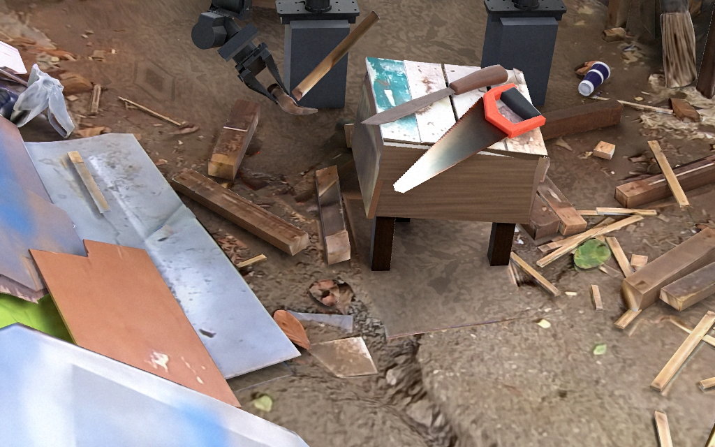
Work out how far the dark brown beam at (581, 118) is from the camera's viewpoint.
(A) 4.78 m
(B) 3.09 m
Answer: (B) 3.09 m
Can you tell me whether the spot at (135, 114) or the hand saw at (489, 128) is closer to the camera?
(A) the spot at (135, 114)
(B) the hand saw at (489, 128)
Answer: (B) the hand saw at (489, 128)
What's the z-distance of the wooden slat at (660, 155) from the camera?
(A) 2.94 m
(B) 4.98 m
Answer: (A) 2.94 m
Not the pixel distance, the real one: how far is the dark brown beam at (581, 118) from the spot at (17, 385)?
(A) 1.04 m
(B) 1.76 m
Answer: (B) 1.76 m
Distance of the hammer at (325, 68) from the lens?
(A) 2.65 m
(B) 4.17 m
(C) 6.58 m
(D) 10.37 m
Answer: (A) 2.65 m
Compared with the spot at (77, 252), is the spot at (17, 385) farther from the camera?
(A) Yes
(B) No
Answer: (B) No
